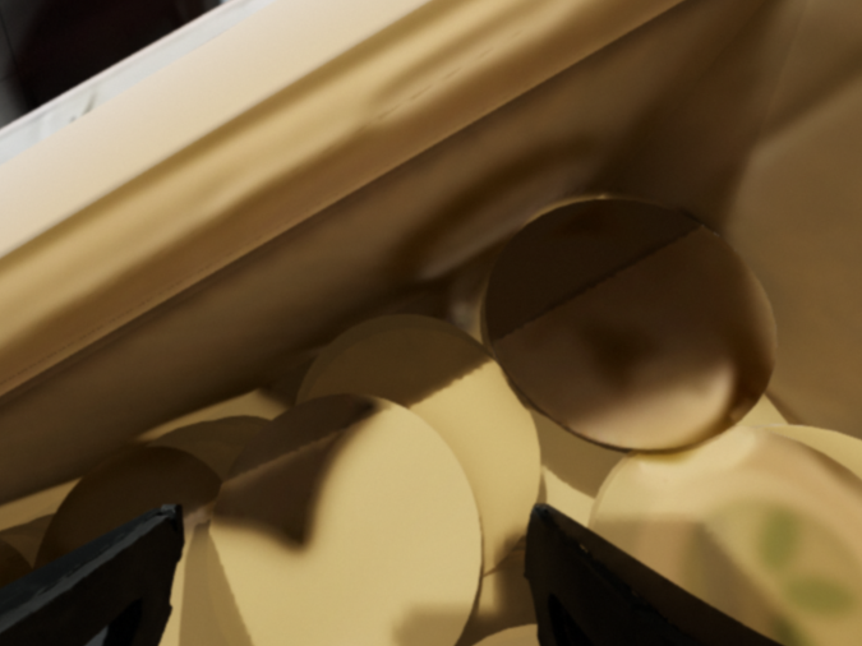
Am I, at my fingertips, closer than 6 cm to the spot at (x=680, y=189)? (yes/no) No
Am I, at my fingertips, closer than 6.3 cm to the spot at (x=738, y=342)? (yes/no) No
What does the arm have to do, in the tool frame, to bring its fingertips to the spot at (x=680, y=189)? Right: 7.8 cm, up: 6.5 cm, forward: 3.5 cm
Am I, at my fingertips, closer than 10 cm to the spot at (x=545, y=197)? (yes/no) Yes
